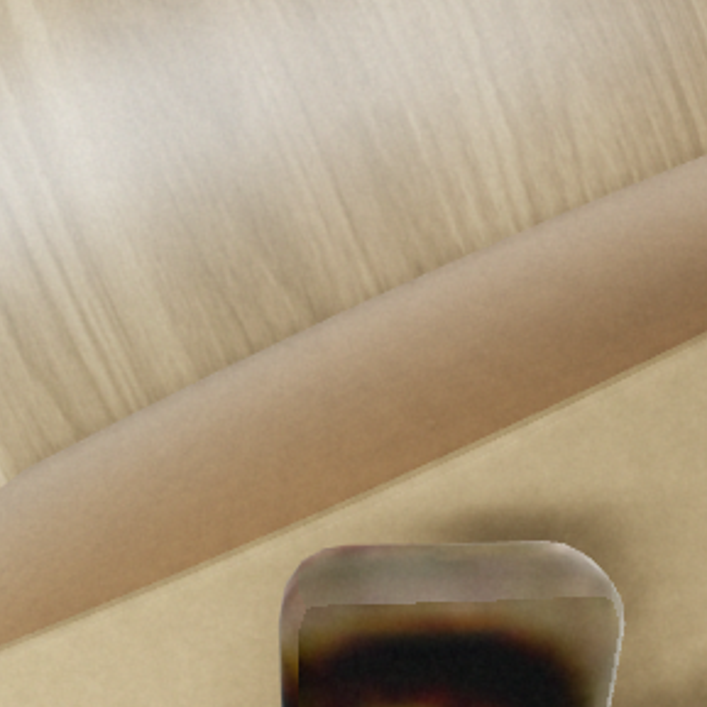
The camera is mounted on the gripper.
Find the distance between the surface at (656, 502) and the surface at (289, 209). In centimetres, please. Between the surface at (656, 502) and the surface at (289, 209), the distance is 27.1 centimeters.
Depth ordering question: the surface at (514, 174) in front of the surface at (656, 502) relative to the camera? (Y/N) N
For this image, determine the depth of the surface at (612, 285). In centimetres, please. The distance from the camera to the surface at (612, 285) is 13.8 centimeters.
i need the depth for the surface at (289, 209)
In centimetres, please. From where the picture was taken, the surface at (289, 209) is about 33.3 centimeters away.
